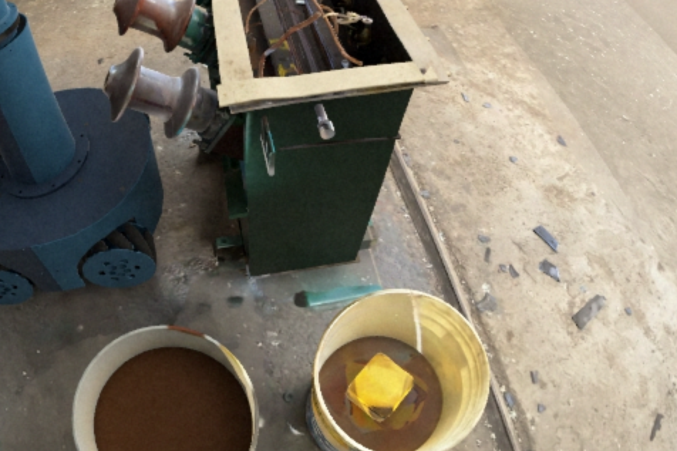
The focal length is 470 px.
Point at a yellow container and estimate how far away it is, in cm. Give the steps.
Position in the image: (370, 389)
Endpoints: (362, 409), (397, 365)
Size in the image = √((397 - 362)² + (409 - 365)²) = 56 px
True size ≈ 11.1 cm
Distance from the camera = focal length · true size / size in the image = 470 · 11.1 / 56 = 93.2 cm
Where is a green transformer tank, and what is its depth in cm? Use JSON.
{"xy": [278, 198], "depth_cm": 88.9}
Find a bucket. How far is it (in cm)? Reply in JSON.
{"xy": [154, 448], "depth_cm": 70.0}
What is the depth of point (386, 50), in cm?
80.1
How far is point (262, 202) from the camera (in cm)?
88.3
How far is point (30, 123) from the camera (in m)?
0.810
